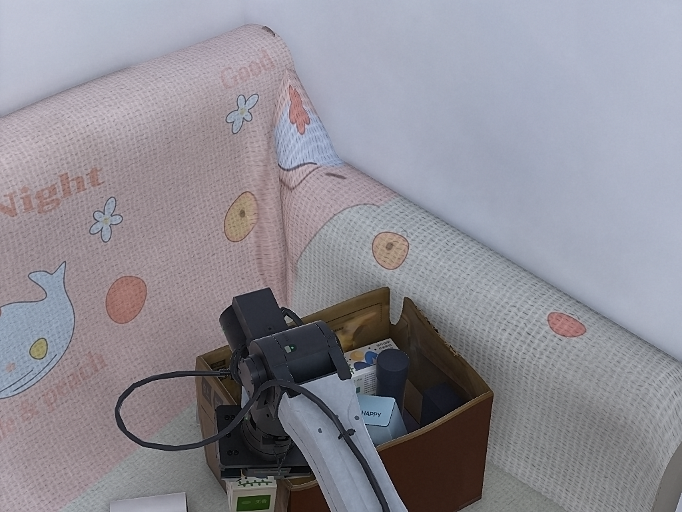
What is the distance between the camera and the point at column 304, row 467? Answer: Roughly 3.7 feet from the viewpoint.
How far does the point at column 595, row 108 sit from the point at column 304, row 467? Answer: I get 1.7 feet.
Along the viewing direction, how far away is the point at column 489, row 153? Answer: I'd estimate 4.7 feet.
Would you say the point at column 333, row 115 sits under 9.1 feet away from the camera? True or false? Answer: true
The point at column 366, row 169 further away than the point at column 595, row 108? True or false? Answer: true
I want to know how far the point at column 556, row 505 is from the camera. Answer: Maybe 4.9 feet.
